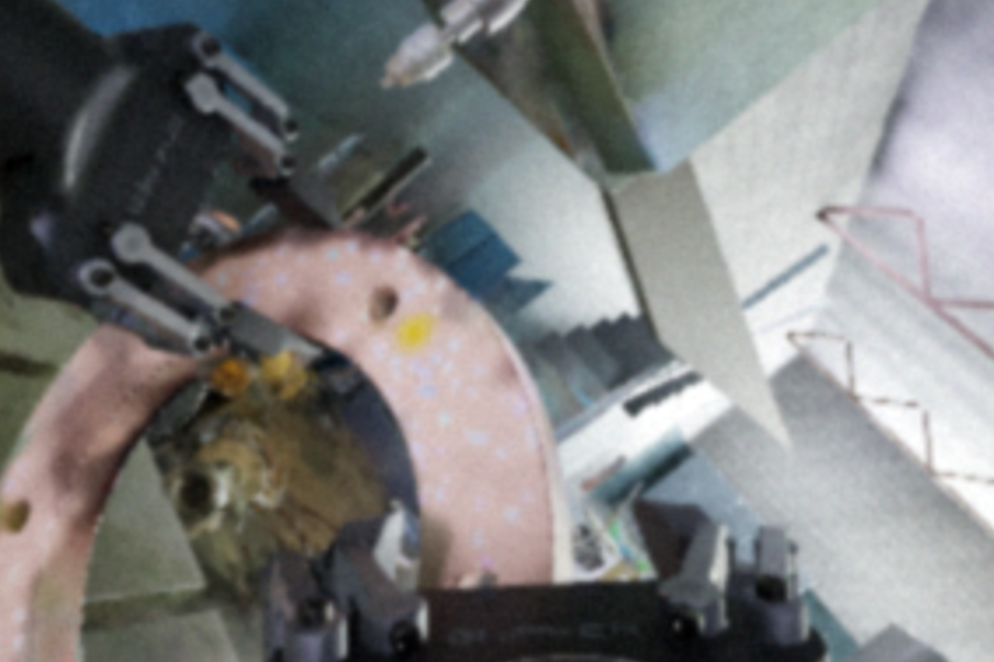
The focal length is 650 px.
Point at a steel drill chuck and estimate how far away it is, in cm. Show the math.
Pixel: (411, 68)
Edge pixels: (381, 85), (453, 31)
Apparent size = sqrt((453 - 381)^2 + (85 - 31)^2) = 90 px
Actual size ≈ 11.9 cm
Distance = focal length * actual size / apparent size = 650 * 11.9 / 90 = 85.9 cm
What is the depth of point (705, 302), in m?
1.805
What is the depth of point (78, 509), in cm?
28.1
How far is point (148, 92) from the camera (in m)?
0.189
